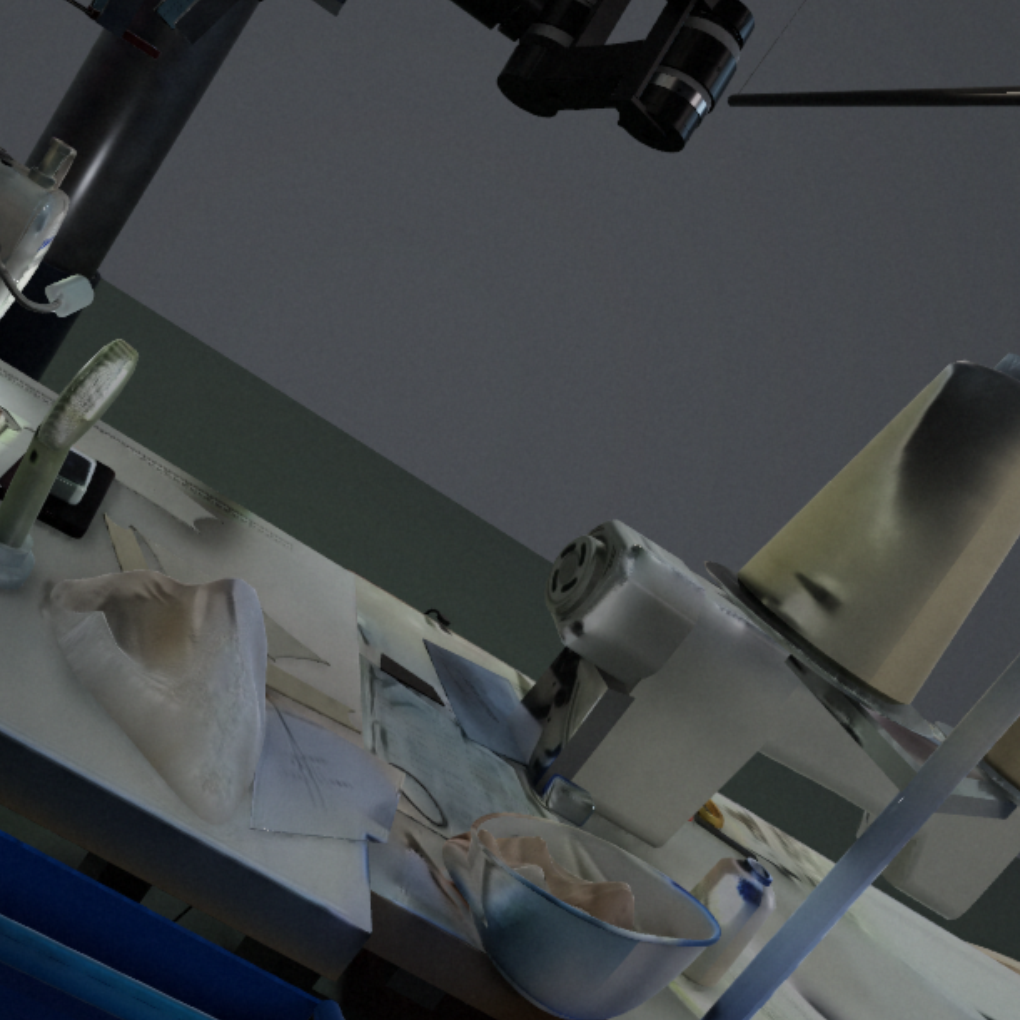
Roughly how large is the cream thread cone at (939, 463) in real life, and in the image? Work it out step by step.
Actual size ≈ 23.4 cm
Opposite edges: (813, 654), (1013, 353)
Size in pixels = √((1013 − 813)² + (654 − 353)²) = 361 px
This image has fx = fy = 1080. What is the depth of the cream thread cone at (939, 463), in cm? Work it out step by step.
Depth = focal length × actual size / size in pixels = 1080 × 23.4 / 361 = 70.0 cm
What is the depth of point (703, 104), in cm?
106.6
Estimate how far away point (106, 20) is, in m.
0.887
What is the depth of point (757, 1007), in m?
0.621
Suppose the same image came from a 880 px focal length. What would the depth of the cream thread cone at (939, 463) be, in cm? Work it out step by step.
Depth = focal length × actual size / size in pixels = 880 × 23.4 / 361 = 57.0 cm
